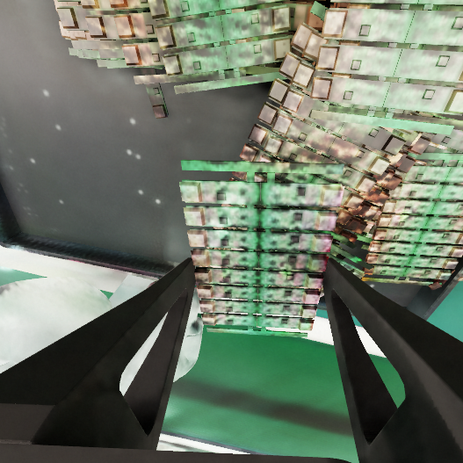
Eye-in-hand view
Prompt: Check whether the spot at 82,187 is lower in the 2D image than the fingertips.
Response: No.

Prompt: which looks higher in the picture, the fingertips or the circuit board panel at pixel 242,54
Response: The circuit board panel at pixel 242,54 is higher in the picture.

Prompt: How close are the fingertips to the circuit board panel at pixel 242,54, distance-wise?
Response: The circuit board panel at pixel 242,54 is 10.8cm away.

